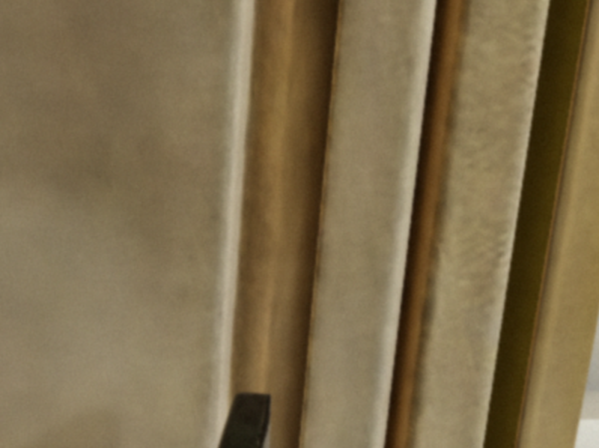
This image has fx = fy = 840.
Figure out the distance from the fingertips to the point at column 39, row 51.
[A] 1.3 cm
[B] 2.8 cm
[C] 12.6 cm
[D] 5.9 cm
[C]

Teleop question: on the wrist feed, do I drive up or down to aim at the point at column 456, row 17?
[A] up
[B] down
[A]

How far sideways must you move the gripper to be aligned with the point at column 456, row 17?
left 0.3 cm

